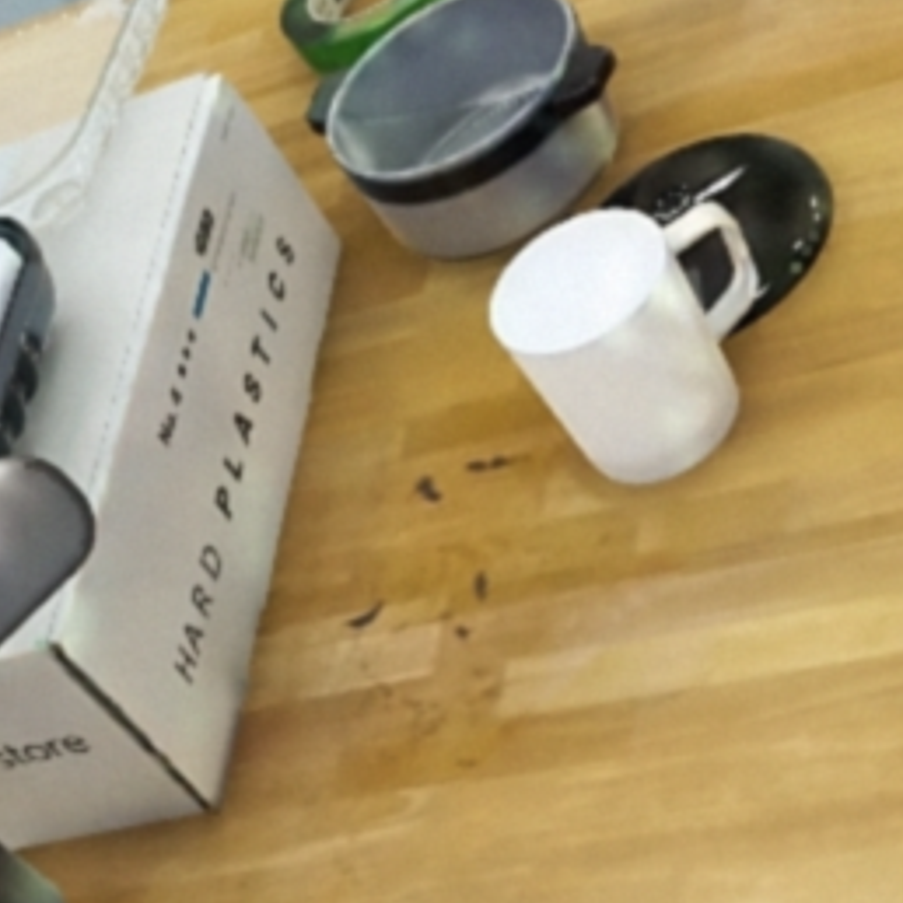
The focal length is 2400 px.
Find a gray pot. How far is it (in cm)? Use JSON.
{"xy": [425, 131], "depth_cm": 114.2}
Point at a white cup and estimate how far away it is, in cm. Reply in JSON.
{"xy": [659, 372], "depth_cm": 89.9}
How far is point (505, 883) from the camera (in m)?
0.854
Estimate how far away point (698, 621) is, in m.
0.886
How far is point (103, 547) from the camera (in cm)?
91.0
